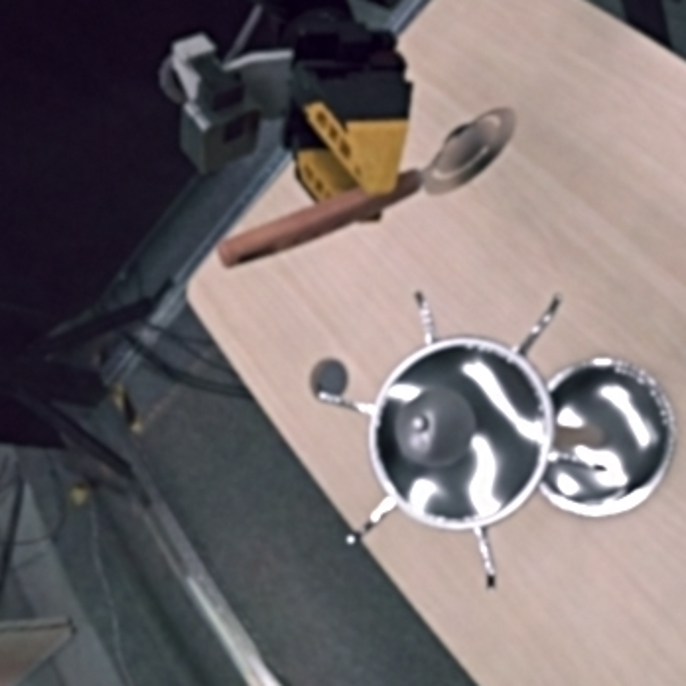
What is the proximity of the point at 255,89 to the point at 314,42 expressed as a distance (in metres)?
0.05

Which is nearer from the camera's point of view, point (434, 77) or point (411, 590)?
point (411, 590)

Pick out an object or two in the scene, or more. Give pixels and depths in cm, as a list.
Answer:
- wooden handled utensil [245,245]: 34.5 cm
- silver metal stand [464,436]: 27.4 cm

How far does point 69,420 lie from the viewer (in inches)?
68.56

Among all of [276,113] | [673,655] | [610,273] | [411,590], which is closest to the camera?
[276,113]

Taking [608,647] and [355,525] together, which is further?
[355,525]

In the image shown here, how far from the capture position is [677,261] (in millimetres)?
630

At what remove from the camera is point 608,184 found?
0.67 meters

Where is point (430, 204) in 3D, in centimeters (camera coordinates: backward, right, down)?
(-77.3, 9.8, -15.3)

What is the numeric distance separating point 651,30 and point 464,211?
15.89 inches

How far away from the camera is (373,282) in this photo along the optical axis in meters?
0.79

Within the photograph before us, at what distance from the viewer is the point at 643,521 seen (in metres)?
0.61

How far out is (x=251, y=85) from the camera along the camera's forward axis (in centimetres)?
40.5

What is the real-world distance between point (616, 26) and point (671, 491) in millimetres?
490

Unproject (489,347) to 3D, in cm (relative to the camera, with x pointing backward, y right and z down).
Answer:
(-30.9, 6.4, 0.3)

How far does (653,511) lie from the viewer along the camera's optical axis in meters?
0.61

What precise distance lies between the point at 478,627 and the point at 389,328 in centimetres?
33.3

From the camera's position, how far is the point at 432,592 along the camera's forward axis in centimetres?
70.1
